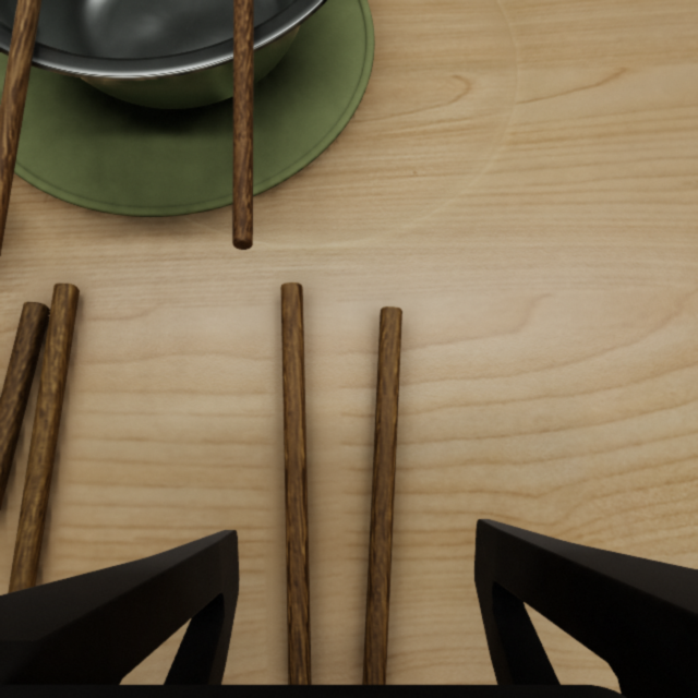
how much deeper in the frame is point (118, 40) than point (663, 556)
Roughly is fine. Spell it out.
five centimetres
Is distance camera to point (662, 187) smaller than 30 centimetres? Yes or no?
yes
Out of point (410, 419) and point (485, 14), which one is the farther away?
point (485, 14)
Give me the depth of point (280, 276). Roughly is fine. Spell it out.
twenty centimetres
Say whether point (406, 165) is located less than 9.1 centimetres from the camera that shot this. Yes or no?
no
